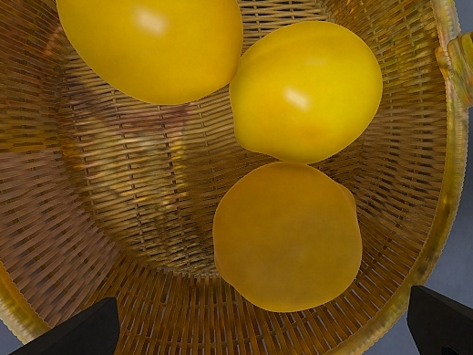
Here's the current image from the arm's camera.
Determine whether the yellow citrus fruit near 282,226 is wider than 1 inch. Yes.
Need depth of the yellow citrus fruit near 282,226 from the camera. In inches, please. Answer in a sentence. The camera is 4.7 inches from the yellow citrus fruit near 282,226.
